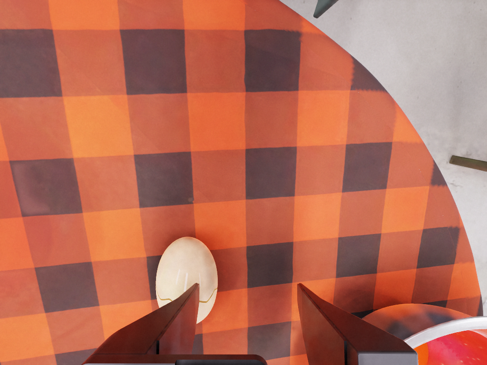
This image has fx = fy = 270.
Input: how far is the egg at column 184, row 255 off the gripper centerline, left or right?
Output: 4.2 cm to the left
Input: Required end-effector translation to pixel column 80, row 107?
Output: 11.3 cm to the left / 12.0 cm up / 0.6 cm forward
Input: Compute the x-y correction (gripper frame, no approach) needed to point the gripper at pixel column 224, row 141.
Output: 1.7 cm to the left / 10.1 cm up
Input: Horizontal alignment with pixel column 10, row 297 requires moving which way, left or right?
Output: left
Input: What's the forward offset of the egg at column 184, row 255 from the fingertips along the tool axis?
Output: 1.1 cm
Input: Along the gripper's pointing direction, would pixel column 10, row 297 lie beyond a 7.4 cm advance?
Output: no
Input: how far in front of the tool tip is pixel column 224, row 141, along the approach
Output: 2.7 cm
